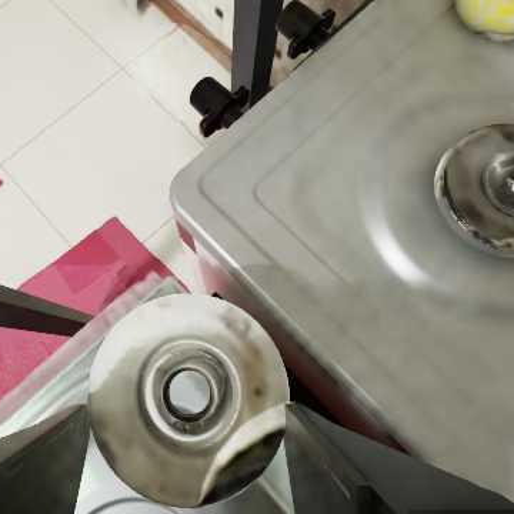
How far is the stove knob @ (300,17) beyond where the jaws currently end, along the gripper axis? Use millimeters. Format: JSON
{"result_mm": 110}
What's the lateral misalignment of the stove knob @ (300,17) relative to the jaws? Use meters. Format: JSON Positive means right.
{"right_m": 0.071}
